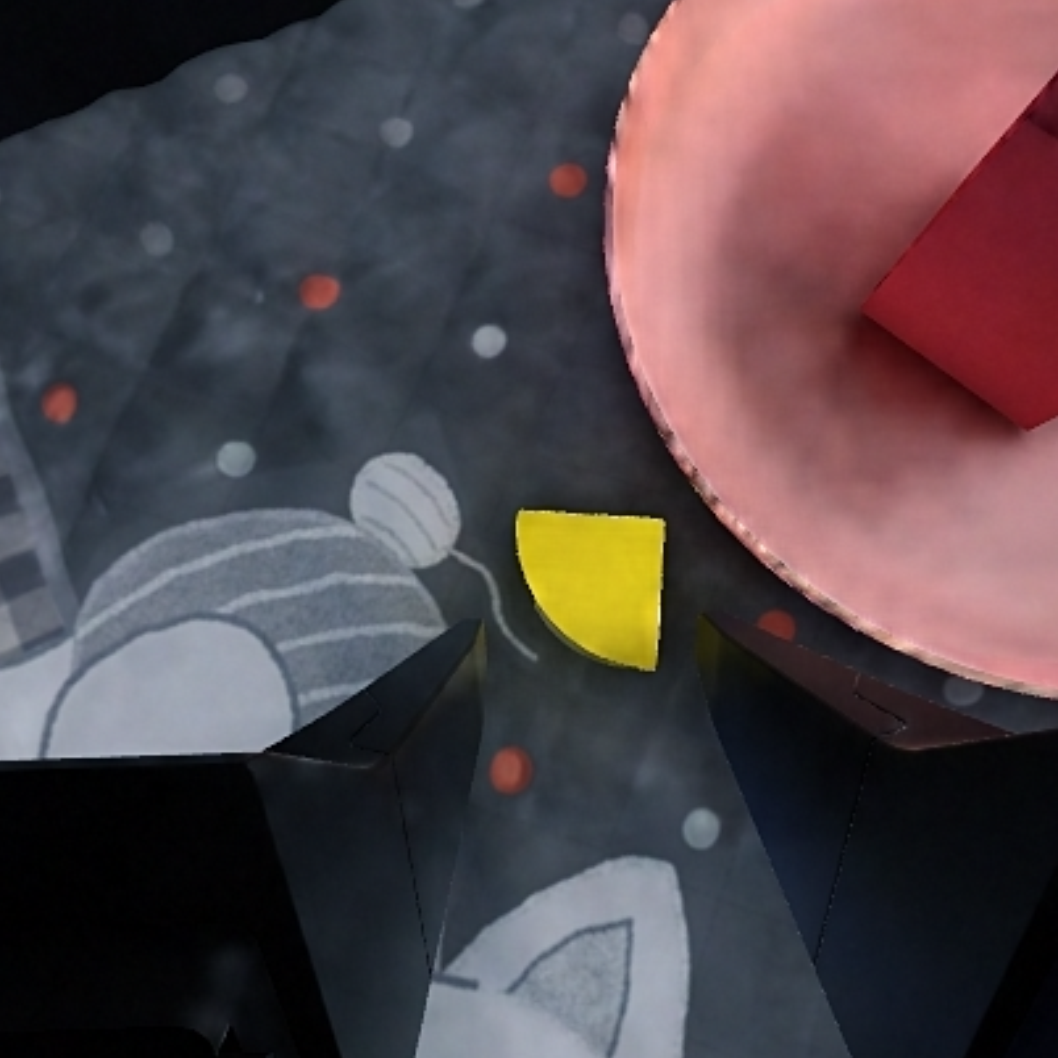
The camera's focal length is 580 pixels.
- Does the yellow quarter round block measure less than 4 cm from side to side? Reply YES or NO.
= YES
